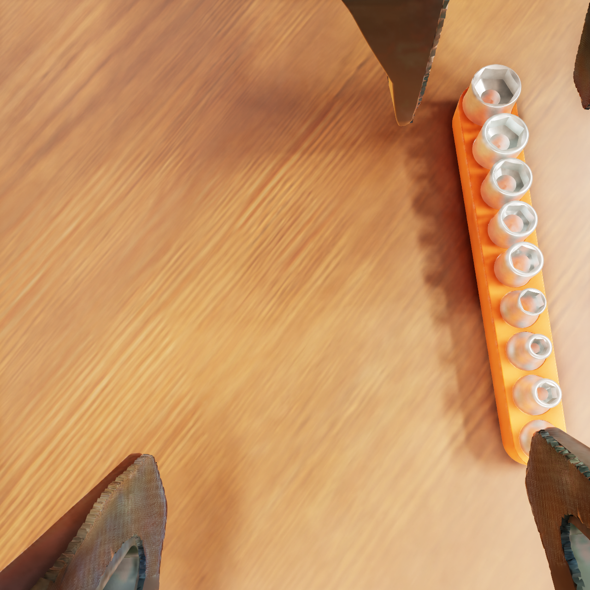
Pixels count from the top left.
Compute the norm of the vector from the metal socket at x=482, y=96 to point x=420, y=550.
Measured point to point, the metal socket at x=482, y=96 and point x=420, y=550 are 14.4 centimeters apart.
In this image, is the metal socket at x=482, y=96 over 7 centimeters away from the camera? True or false?
True.
Which is the more distant of point x=557, y=530 and point x=245, y=445?
Given point x=557, y=530 and point x=245, y=445, the farther one from the lens is point x=245, y=445.
